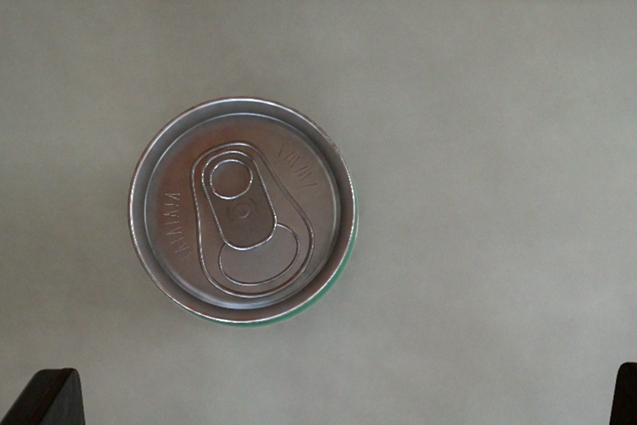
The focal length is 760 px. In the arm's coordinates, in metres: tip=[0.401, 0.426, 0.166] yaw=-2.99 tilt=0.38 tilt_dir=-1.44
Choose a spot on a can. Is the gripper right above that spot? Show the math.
Can: at (266, 241)
Going straight down, the gripper lands at: (320, 335)
Offset right in the image ≈ -0.016 m
Offset up in the image ≈ 0.028 m
Image right, in the arm's axes = (cos(yaw), sin(yaw)) = (cos(-2.99), sin(-2.99)) = (-0.989, -0.151)
Image up, in the arm's axes = (-sin(yaw), cos(yaw)) = (0.151, -0.989)
Move = offset right × image right + offset up × image up = -0.016 × (-0.989, -0.151) + 0.028 × (0.151, -0.989) = (0.020, -0.025) m
Goal = tip + move = (0.401, 0.426) + (0.020, -0.025) = (0.421, 0.401) m
Distance to move = √(0.020² + (-0.025)²) = 0.032 m
Lined up (within 0.02 m)? 0.032 ≥ 0.02, so no
